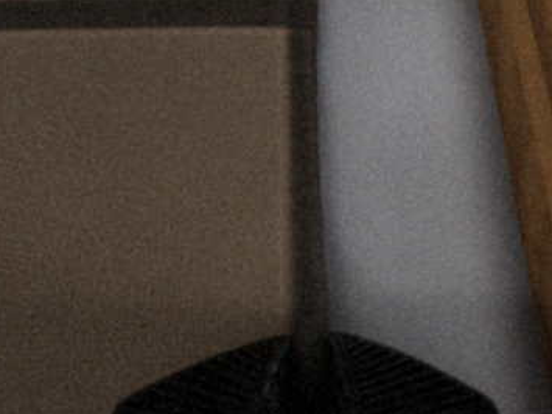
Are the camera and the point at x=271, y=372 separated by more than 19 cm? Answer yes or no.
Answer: No
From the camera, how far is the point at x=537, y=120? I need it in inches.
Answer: Around 6.1 in
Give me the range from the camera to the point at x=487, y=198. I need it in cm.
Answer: Around 17.2 cm
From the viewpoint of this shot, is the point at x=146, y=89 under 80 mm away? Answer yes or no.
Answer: No
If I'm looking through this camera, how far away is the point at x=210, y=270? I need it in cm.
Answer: Around 16.7 cm
